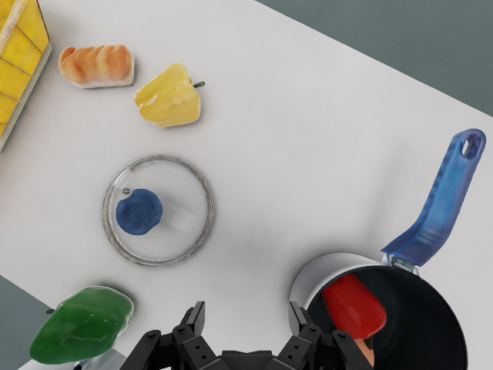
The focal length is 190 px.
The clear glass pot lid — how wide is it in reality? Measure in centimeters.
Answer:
about 17.0 cm
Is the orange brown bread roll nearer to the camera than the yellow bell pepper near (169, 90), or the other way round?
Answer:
the yellow bell pepper
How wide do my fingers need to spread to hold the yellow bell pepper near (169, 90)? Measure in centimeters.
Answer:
about 9.0 cm
